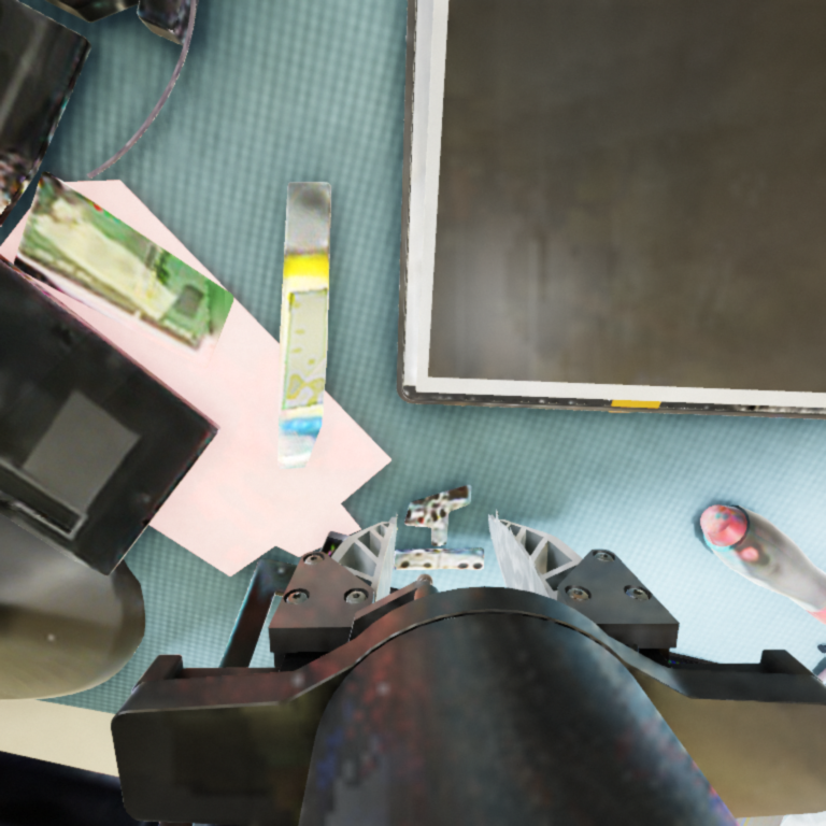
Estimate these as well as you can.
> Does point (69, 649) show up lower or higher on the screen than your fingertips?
Point (69, 649) is lower in the picture.
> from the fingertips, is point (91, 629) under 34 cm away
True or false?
true
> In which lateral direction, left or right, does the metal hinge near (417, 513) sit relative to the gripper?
Left for the metal hinge near (417, 513).
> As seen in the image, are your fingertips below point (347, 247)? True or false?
True.
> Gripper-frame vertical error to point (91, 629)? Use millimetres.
It's 74 mm down in the gripper's frame.
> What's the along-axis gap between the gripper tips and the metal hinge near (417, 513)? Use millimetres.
Approximately 6 mm.
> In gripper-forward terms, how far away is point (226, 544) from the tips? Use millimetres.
8 mm along the approach axis.
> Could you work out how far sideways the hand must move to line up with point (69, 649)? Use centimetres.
18.9 cm to the left, approximately.
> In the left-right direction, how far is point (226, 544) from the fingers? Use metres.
Best guess: 0.101 m to the left.
